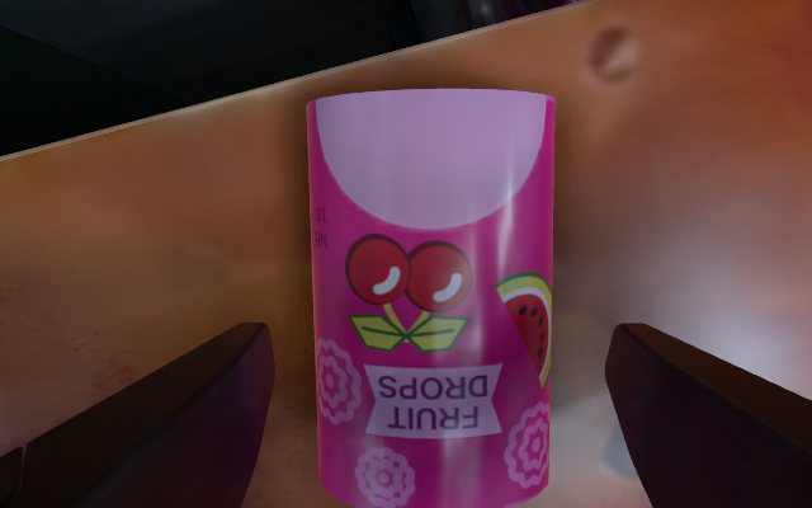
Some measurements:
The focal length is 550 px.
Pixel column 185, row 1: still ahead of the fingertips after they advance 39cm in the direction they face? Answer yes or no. no
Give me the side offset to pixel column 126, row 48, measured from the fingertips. left: 13.1cm
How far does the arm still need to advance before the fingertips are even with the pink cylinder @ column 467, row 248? 0.5cm
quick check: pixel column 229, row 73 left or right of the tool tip left
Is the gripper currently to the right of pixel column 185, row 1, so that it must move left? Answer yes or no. yes
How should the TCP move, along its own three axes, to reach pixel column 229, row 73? left: 11.4cm, down: 2.8cm, forward: 28.2cm
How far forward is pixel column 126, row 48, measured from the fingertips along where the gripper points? 19.5cm
